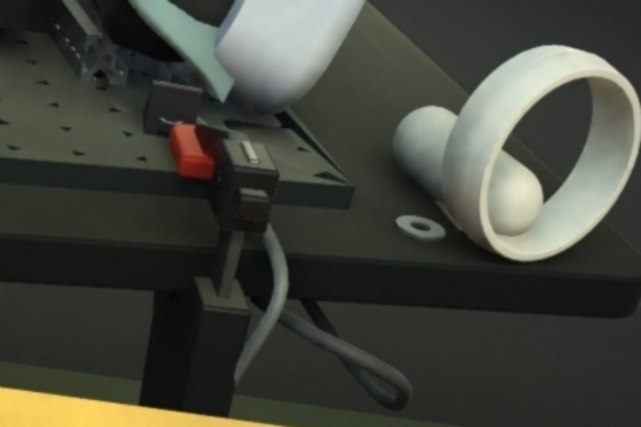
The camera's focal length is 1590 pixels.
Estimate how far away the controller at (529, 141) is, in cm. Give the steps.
Real size ≈ 8.1 cm
Edge pixels: (452, 219), (608, 63)
Size in pixels = √((608 − 452)² + (219 − 63)²) = 221 px
Depth = focal length × real size / size in pixels = 1590 × 8.1 / 221 = 58.3 cm
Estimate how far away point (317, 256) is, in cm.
60.0
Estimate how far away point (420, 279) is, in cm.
61.6
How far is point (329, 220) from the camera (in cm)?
63.3
